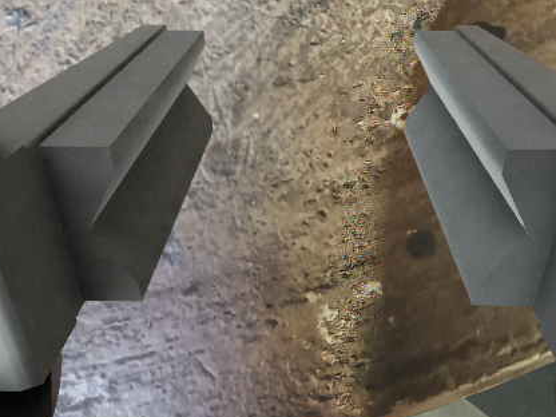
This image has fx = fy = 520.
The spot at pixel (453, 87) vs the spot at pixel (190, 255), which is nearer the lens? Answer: spot at pixel (453, 87)
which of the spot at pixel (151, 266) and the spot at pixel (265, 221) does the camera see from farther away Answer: spot at pixel (265, 221)
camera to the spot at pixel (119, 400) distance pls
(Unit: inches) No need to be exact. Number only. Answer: 7
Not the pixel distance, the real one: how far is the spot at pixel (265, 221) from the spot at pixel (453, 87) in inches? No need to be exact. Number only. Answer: 4
